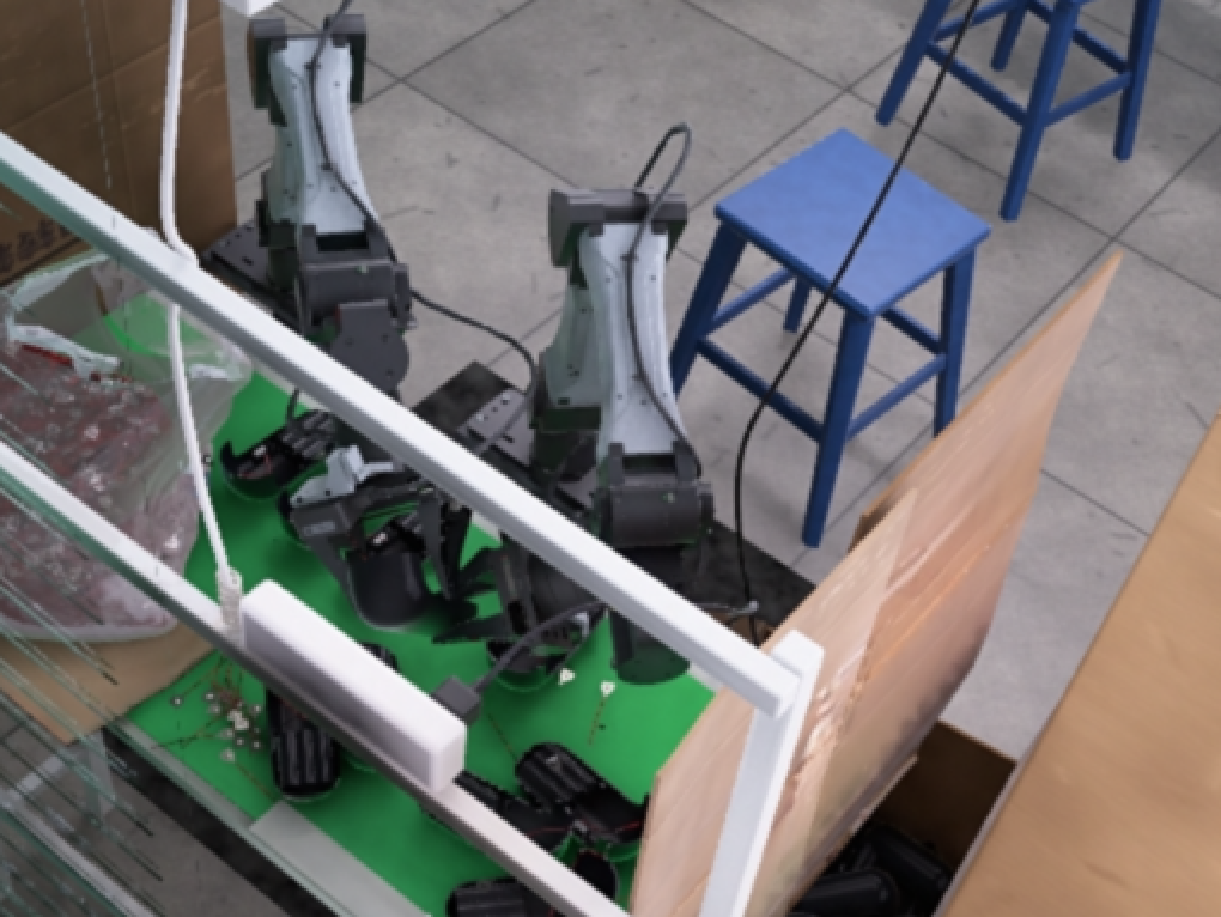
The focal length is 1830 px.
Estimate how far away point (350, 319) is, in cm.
133.5
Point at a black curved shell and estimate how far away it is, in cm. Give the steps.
Location: (393, 597)
Edges: (393, 631), (417, 553)
Size in the image = √((417 - 393)² + (631 - 553)²) = 82 px
Physical size ≈ 6.3 cm
Depth = focal length × physical size / size in the image = 1830 × 6.3 / 82 = 140.6 cm
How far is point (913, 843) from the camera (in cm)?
226.2
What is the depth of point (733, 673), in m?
0.87
